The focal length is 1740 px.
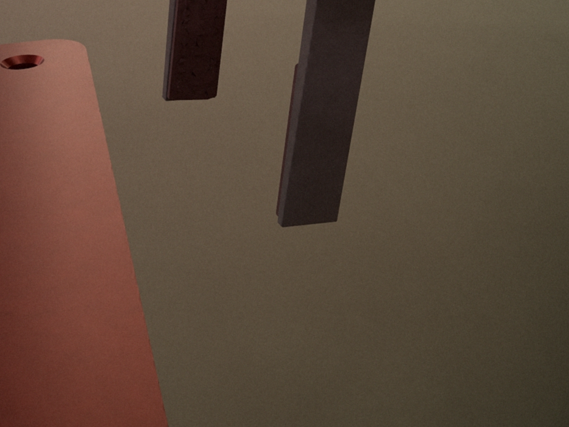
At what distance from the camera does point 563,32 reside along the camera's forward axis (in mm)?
1279

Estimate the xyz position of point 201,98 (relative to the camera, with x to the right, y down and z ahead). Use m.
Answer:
(-0.031, -0.043, 0.652)

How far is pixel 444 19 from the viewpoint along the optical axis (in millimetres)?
1323

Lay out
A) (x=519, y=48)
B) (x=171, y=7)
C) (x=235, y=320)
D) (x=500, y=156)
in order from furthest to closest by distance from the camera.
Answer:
(x=519, y=48) > (x=500, y=156) > (x=235, y=320) > (x=171, y=7)

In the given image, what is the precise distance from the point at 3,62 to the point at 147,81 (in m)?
0.734

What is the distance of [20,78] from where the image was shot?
0.486 metres

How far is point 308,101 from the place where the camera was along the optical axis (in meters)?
0.545

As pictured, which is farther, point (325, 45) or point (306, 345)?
point (306, 345)

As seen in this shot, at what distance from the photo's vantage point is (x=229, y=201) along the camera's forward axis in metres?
1.033

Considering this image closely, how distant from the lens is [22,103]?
1.533 feet

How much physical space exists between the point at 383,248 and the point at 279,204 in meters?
0.400

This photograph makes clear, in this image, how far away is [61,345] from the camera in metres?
0.341

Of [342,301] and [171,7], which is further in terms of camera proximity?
[342,301]

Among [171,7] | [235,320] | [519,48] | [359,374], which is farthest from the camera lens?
[519,48]

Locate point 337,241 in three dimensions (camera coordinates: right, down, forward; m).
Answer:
(0.030, 0.016, 0.974)

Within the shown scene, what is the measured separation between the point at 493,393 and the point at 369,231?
7.53 inches

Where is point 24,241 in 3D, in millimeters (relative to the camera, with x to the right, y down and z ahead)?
(-58, 6, 387)

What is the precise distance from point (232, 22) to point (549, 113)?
31.1 centimetres

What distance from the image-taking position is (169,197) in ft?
3.423

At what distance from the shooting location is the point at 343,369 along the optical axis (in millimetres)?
842

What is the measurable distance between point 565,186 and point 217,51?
42.8 centimetres

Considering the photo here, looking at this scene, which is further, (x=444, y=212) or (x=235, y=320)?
(x=444, y=212)

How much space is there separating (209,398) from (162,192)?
251mm
